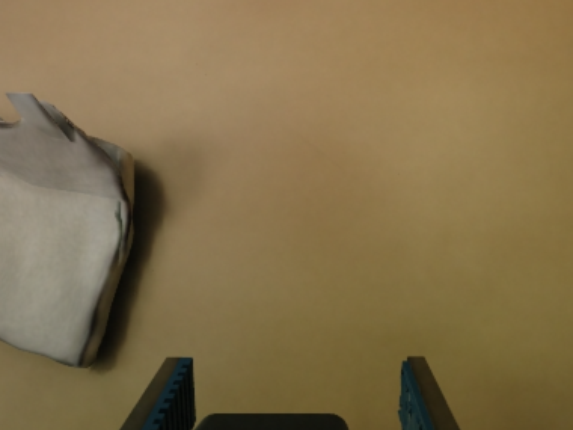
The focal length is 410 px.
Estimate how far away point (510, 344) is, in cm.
22.8
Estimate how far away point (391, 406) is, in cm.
23.1
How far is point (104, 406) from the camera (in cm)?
25.6
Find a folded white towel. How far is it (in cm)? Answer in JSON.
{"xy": [53, 181], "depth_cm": 25.9}
